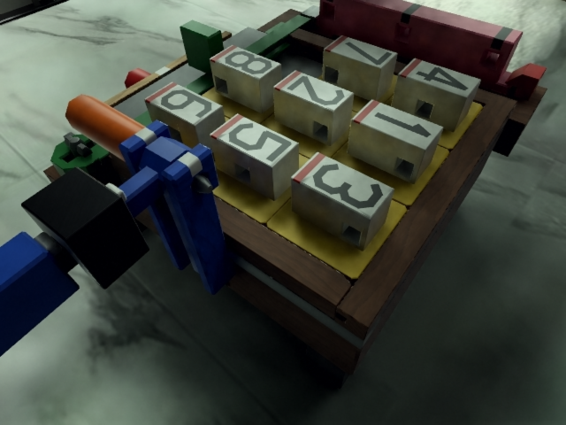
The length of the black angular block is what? Somewhere around 4 cm.
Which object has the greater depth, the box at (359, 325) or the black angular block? Looks like the box.
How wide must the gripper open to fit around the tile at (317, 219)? 5 cm or so.
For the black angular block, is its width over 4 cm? nope
